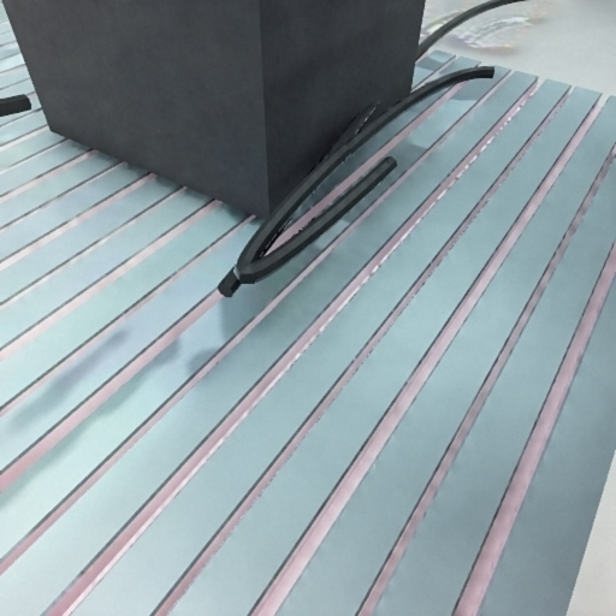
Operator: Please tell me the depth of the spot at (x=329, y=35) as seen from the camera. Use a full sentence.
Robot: The z-distance from the camera to the spot at (x=329, y=35) is 19.5 centimeters.
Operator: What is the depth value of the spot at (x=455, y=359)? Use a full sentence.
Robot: The camera is separated from the spot at (x=455, y=359) by 17.4 centimeters.
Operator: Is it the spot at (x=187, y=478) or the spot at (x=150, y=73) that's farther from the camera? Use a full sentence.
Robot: Of the spot at (x=187, y=478) and the spot at (x=150, y=73), the camera is farther from the spot at (x=150, y=73).
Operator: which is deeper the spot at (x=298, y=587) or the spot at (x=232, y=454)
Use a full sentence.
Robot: Comparing the spot at (x=298, y=587) with the spot at (x=232, y=454), the object at greater depth is the spot at (x=232, y=454).
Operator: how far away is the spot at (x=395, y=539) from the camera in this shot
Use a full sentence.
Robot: The camera is separated from the spot at (x=395, y=539) by 13.3 centimeters.
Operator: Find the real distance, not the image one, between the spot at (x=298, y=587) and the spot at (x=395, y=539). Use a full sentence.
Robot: A string stretched from the spot at (x=298, y=587) to the spot at (x=395, y=539) would measure 2.8 centimeters.
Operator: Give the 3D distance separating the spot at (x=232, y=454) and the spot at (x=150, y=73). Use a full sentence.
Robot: The spot at (x=232, y=454) and the spot at (x=150, y=73) sit about 14.9 centimeters from each other.
